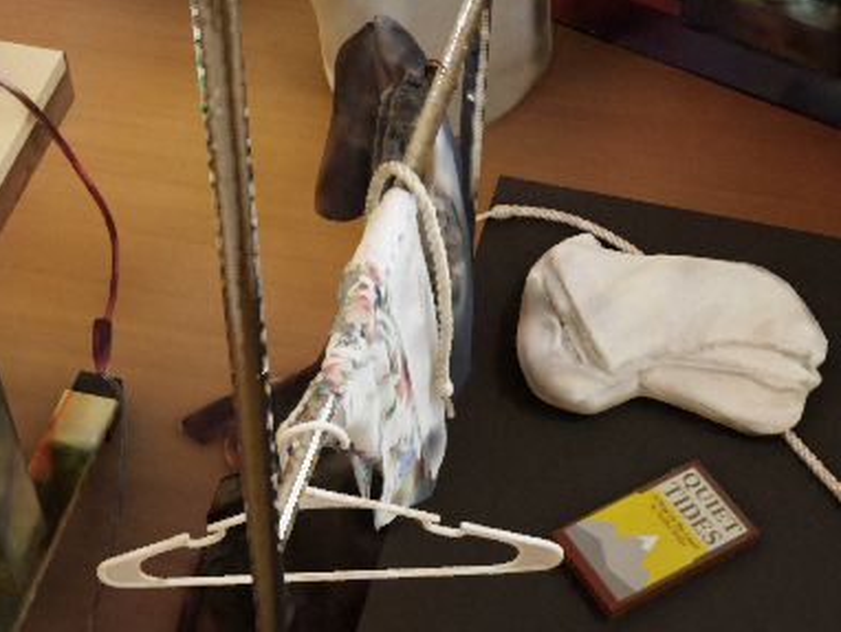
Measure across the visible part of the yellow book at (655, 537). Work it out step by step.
Actual span ≈ 10.7 cm
Endpoints: (632, 493), (680, 583)
Apparent span = √((680 − 632)² + (583 − 493)²) = 102 px
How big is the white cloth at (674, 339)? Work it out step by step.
Actual span ≈ 32.5 cm
Endpoints: (520, 311), (816, 366)
Apparent span = √((816 − 520)² + (366 − 311)²) = 301 px
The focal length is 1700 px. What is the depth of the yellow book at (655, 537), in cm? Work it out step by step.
Depth = focal length × actual span / apparent span = 1700 × 10.7 / 102 = 178.3 cm
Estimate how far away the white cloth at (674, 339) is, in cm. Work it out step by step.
Depth = focal length × actual span / apparent span = 1700 × 32.5 / 301 = 183.6 cm
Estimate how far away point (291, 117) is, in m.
2.85
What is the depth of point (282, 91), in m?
2.90
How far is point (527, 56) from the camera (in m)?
2.81
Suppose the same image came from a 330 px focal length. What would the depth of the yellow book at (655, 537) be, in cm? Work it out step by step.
Depth = focal length × actual span / apparent span = 330 × 10.7 / 102 = 34.6 cm
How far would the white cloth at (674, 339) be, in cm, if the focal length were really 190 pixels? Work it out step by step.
Depth = focal length × actual span / apparent span = 190 × 32.5 / 301 = 20.5 cm
